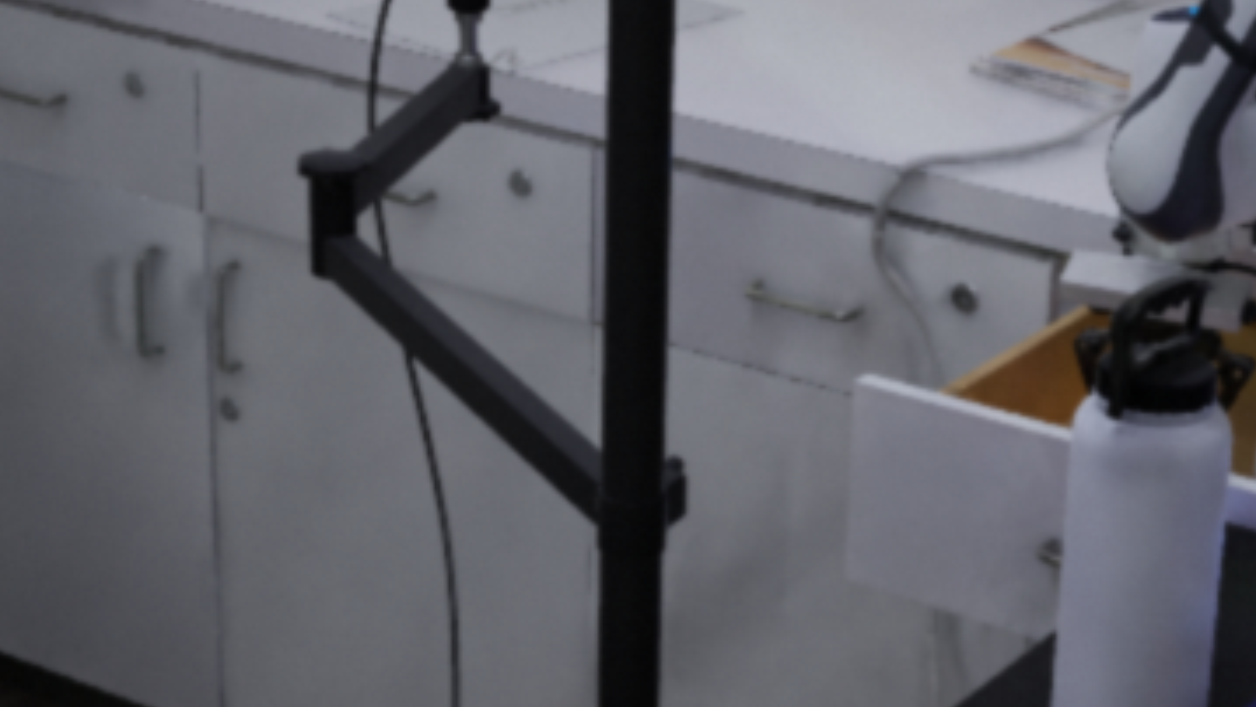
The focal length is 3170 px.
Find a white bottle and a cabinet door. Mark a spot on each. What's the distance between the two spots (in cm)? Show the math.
White bottle: pixel (1159, 701), depth ≈ 178.1 cm
Cabinet door: pixel (113, 379), depth ≈ 310.9 cm
Offset across the image ≈ 94.9 cm
Depth offset = 310.9 − 178.1 = 132.8 cm
Straight-line distance = √(offset across the image² + depth offset²) = √(94.9² + 132.8²) = 163.2 cm
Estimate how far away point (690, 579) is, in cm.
280.8
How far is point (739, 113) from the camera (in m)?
2.67
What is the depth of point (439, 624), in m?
2.99
